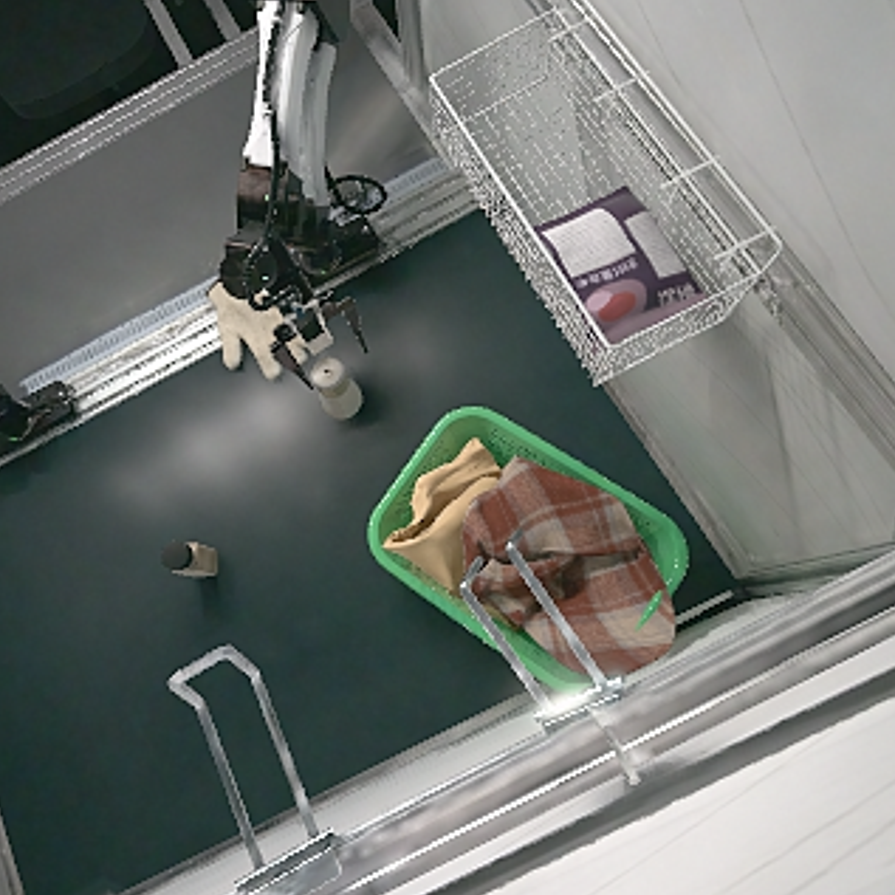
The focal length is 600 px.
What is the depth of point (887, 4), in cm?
36.9
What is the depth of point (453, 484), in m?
0.856
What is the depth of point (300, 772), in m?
0.876
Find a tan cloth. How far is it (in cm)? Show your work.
Pixel: (478, 472)
Edges: (424, 572), (488, 450)
Apparent span = sqrt((488 - 424)^2 + (572 - 450)^2) = 138 px
Real span ≈ 20.4 cm
Depth = focal length * real span / apparent span = 600 * 20.4 / 138 = 88.7 cm
